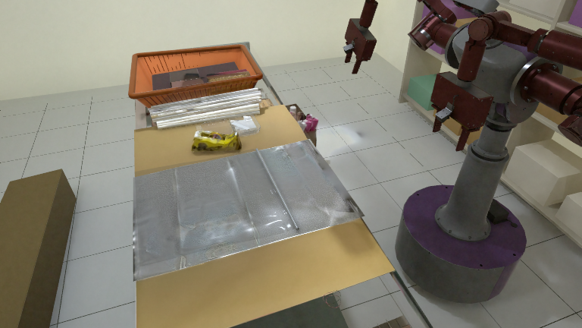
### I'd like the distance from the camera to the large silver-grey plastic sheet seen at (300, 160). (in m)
1.33

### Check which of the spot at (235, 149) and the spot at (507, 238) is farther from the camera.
spot at (507, 238)

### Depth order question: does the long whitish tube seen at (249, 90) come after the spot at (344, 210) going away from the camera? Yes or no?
yes

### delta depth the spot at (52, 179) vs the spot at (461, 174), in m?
0.57

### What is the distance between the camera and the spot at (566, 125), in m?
1.02

